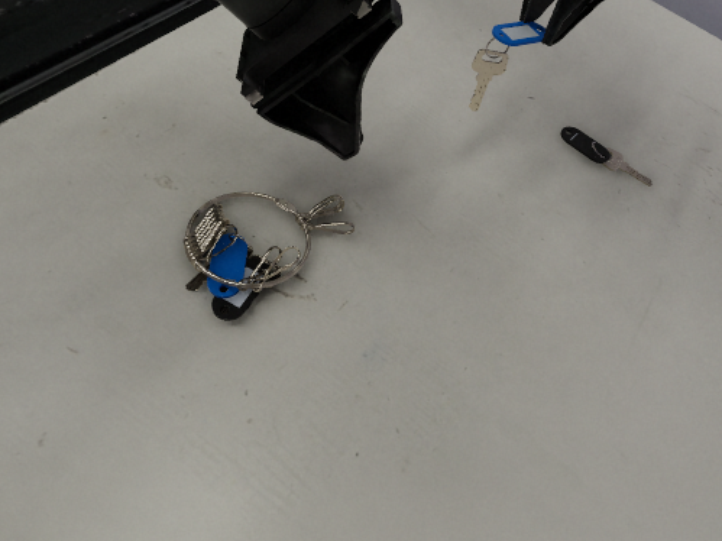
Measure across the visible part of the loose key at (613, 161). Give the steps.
Actual span ≈ 9.1 cm
Edge pixels: (561, 131), (650, 182)
Span in the image = √((650 - 561)² + (182 - 131)²) = 103 px
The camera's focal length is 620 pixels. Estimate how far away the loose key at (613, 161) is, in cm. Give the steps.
Distance from the camera = focal length × actual span / span in the image = 620 × 9.1 / 103 = 54.8 cm
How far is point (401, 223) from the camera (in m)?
0.468
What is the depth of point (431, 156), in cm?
51.6
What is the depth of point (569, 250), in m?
0.490
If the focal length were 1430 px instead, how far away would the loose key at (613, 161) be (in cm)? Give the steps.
Distance from the camera = focal length × actual span / span in the image = 1430 × 9.1 / 103 = 126.3 cm
